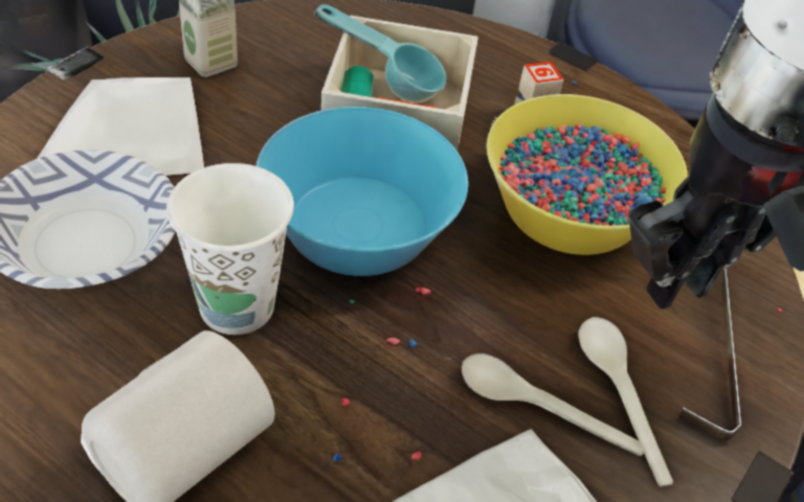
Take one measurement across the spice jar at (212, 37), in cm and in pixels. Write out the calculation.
Real size ≈ 5.6 cm
Edge pixels: (182, 39), (236, 36)
Apparent size = √((236 - 182)² + (39 - 36)²) = 54 px
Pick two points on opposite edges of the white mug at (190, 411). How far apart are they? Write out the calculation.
Real size ≈ 12.3 cm
Edge pixels: (103, 476), (253, 365)
Apparent size = √((253 - 103)² + (476 - 365)²) = 187 px
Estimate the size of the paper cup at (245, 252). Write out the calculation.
Real size ≈ 12.8 cm
Edge pixels: (216, 165), (268, 319)
Apparent size = √((268 - 216)² + (319 - 165)²) = 163 px
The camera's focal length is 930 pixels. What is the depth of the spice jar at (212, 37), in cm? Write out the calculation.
Distance from the camera = focal length × real size / apparent size = 930 × 5.6 / 54 = 96.4 cm
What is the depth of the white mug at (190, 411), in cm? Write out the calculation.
Distance from the camera = focal length × real size / apparent size = 930 × 12.3 / 187 = 61.2 cm
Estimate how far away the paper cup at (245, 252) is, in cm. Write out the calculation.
Distance from the camera = focal length × real size / apparent size = 930 × 12.8 / 163 = 73.0 cm
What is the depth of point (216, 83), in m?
0.94
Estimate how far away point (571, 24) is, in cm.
219.4
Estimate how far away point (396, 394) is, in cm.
70.0
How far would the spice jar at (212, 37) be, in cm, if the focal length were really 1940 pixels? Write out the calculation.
Distance from the camera = focal length × real size / apparent size = 1940 × 5.6 / 54 = 201.2 cm
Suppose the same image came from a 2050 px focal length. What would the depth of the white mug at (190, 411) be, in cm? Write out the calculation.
Distance from the camera = focal length × real size / apparent size = 2050 × 12.3 / 187 = 134.8 cm
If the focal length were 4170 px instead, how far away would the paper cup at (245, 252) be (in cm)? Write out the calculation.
Distance from the camera = focal length × real size / apparent size = 4170 × 12.8 / 163 = 327.5 cm
